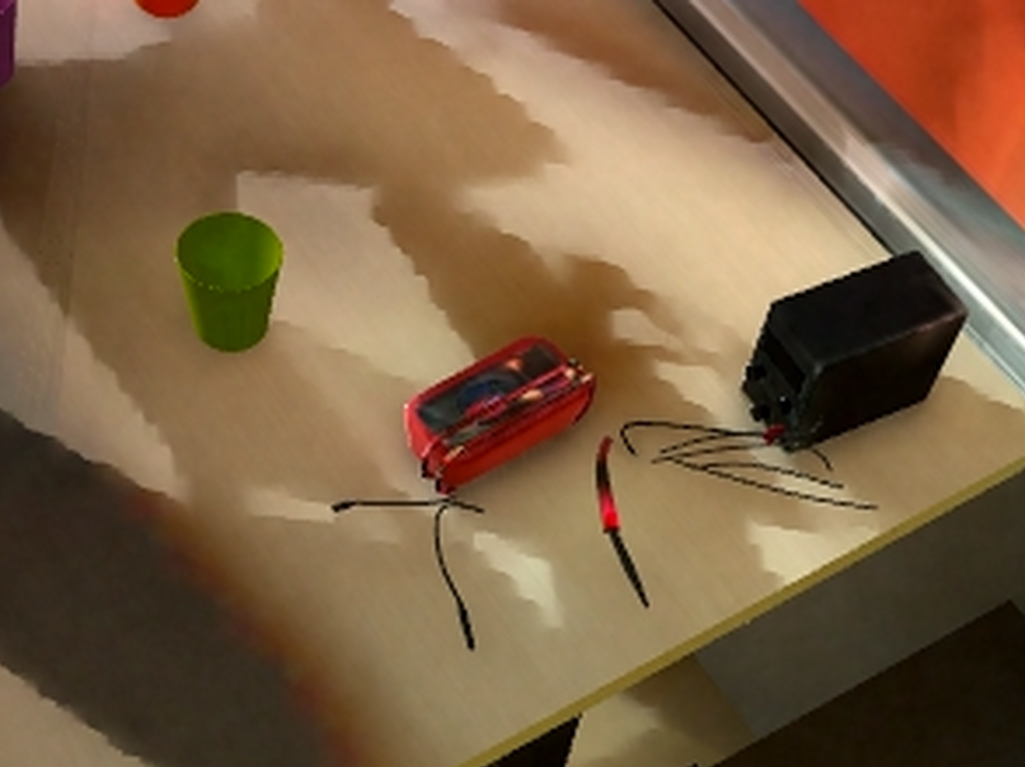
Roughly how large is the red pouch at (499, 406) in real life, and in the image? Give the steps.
True size ≈ 13.8 cm
Endpoints: (414, 455), (576, 362)
Size in pixels = √((576 - 414)² + (455 - 362)²) = 187 px
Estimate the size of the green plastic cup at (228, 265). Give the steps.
True size ≈ 10.1 cm
Endpoints: (228, 213), (228, 352)
Size in pixels = 352 - 213 = 139 px
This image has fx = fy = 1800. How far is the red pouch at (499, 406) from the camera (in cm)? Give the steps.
Distance from the camera = focal length × true size / size in pixels = 1800 × 13.8 / 187 = 132.8 cm
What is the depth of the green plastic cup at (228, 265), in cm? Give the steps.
Distance from the camera = focal length × true size / size in pixels = 1800 × 10.1 / 139 = 130.8 cm
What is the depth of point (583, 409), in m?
1.349
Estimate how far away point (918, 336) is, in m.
1.308
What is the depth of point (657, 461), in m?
1.334
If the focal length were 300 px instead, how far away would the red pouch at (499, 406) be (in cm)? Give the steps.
Distance from the camera = focal length × true size / size in pixels = 300 × 13.8 / 187 = 22.1 cm
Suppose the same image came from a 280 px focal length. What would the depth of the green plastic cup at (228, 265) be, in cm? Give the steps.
Distance from the camera = focal length × true size / size in pixels = 280 × 10.1 / 139 = 20.3 cm
